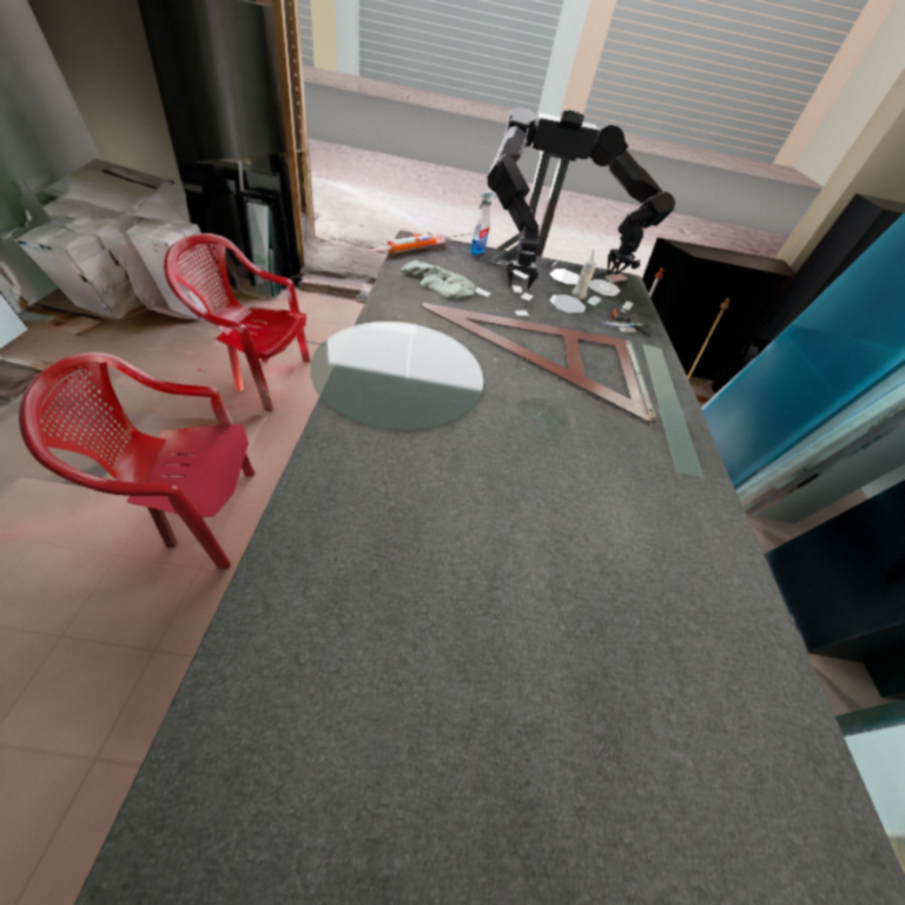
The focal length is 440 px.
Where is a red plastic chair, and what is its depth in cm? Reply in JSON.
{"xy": [295, 323], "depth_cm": 227.6}
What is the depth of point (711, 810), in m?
0.74
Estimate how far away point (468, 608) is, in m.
0.91
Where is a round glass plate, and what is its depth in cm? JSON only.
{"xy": [438, 387], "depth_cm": 137.2}
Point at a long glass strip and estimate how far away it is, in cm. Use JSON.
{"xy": [658, 375], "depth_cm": 161.4}
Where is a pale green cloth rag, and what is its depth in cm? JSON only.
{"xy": [448, 279], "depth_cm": 185.7}
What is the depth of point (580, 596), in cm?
96.9
